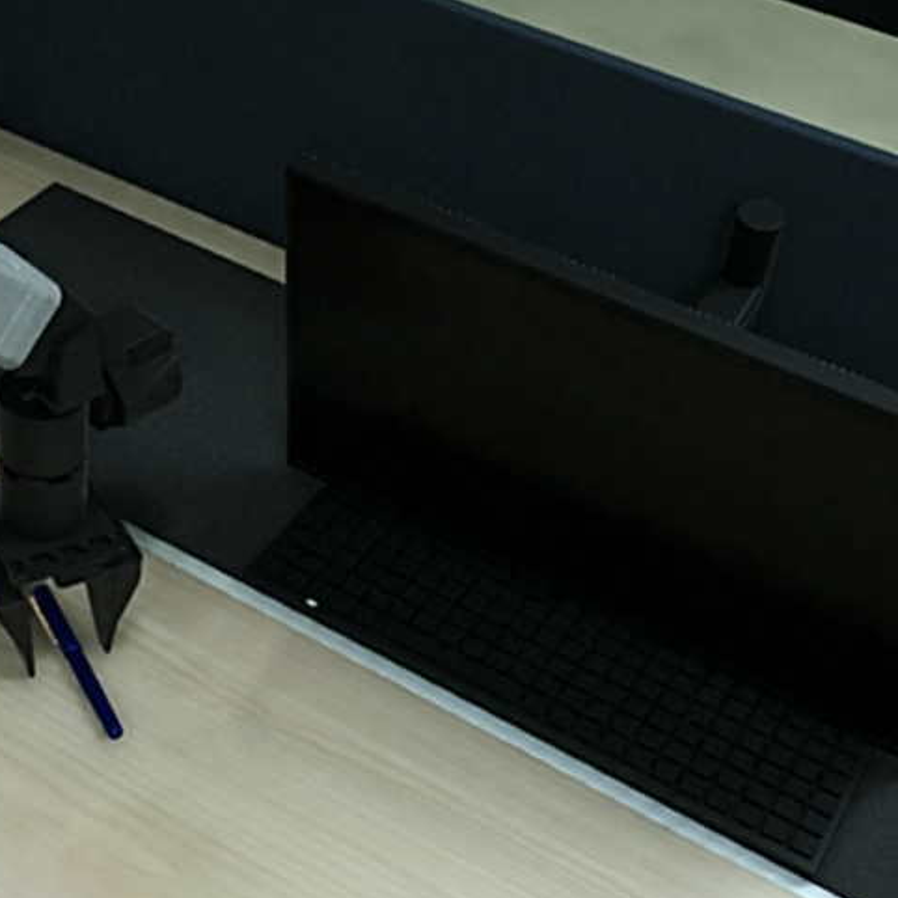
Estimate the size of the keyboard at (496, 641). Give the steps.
Actual size ≈ 43.0 cm
Opposite edges: (279, 533), (843, 815)
Size in pixels = √((843 - 279)² + (815 - 533)²) = 631 px
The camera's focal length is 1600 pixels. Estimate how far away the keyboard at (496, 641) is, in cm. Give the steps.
Depth = focal length · actual size / size in pixels = 1600 · 43.0 / 631 = 109.0 cm
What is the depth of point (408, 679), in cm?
110.6
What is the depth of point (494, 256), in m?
0.953
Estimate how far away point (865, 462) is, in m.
0.904
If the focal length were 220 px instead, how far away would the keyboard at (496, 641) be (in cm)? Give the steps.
Depth = focal length · actual size / size in pixels = 220 · 43.0 / 631 = 15.0 cm
